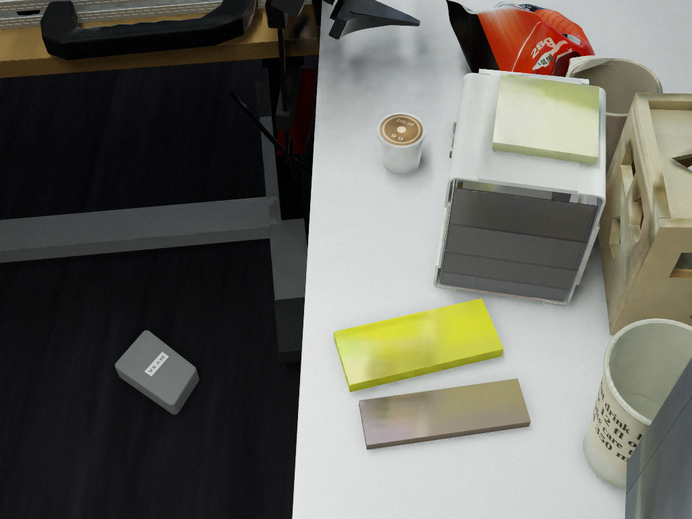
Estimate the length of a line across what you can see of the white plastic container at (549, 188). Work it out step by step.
Physical size ≈ 11.4 cm
Opposite edges: (448, 174), (605, 197)
Apparent size = √((605 - 448)² + (197 - 174)²) = 159 px
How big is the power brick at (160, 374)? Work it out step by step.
Physical size ≈ 14.2 cm
Opposite edges: (127, 348), (188, 396)
Apparent size = √((188 - 127)² + (396 - 348)²) = 78 px
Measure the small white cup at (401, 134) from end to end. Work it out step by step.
Physical size ≈ 5.9 cm
Opposite edges: (401, 112), (401, 175)
Apparent size = 175 - 112 = 63 px
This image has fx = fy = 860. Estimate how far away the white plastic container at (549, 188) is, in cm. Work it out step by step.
Depth = focal length × physical size / apparent size = 860 × 11.4 / 159 = 61.7 cm
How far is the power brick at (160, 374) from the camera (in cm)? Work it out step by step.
Depth = focal length × physical size / apparent size = 860 × 14.2 / 78 = 156.6 cm
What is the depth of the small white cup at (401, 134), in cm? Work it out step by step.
Depth = focal length × physical size / apparent size = 860 × 5.9 / 63 = 80.5 cm
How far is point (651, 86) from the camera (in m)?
0.758
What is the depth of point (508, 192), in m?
0.752
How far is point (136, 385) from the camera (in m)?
1.527
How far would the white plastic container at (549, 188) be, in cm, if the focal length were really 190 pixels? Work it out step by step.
Depth = focal length × physical size / apparent size = 190 × 11.4 / 159 = 13.6 cm
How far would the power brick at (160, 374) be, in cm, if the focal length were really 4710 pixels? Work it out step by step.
Depth = focal length × physical size / apparent size = 4710 × 14.2 / 78 = 857.5 cm
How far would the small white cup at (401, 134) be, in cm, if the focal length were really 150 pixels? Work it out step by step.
Depth = focal length × physical size / apparent size = 150 × 5.9 / 63 = 14.0 cm
